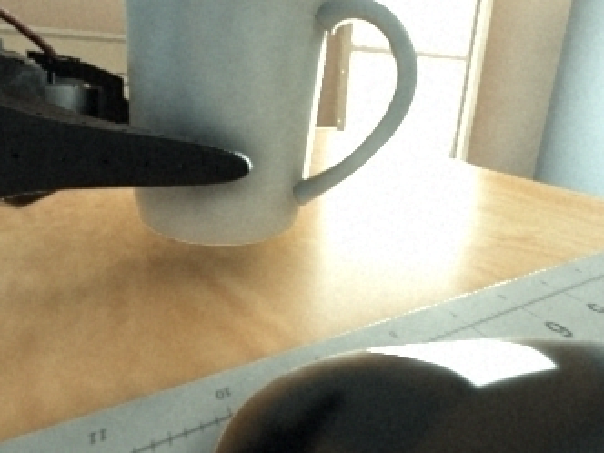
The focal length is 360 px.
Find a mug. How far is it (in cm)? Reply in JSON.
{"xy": [231, 86], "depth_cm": 11.1}
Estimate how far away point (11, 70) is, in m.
0.100
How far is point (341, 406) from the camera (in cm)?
5.2
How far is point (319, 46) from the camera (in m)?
0.129
